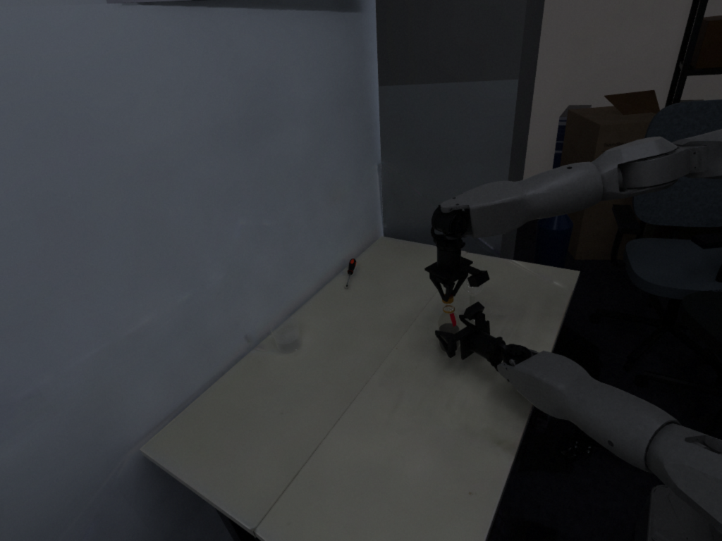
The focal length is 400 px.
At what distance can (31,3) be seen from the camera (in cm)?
66.0

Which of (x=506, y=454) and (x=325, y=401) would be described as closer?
(x=506, y=454)

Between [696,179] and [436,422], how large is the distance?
179.5 cm

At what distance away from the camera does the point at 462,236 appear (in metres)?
0.922

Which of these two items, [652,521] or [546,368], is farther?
[652,521]

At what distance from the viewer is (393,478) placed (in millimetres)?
827

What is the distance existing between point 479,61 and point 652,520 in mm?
1506

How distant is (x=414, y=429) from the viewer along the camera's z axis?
3.019ft

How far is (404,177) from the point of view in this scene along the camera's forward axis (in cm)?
166.8

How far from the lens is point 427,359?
1.104 metres

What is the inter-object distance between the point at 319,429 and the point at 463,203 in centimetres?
62.5

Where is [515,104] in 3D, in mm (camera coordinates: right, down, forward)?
(520, -558, 1334)

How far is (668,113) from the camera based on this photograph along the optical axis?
69.22 inches

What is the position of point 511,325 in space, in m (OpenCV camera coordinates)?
(0.449, 0.163, 1.183)

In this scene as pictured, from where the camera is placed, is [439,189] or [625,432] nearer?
[625,432]

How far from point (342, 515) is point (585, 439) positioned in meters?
1.213

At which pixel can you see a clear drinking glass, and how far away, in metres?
(280, 330), 1.230 metres

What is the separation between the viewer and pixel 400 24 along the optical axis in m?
1.432
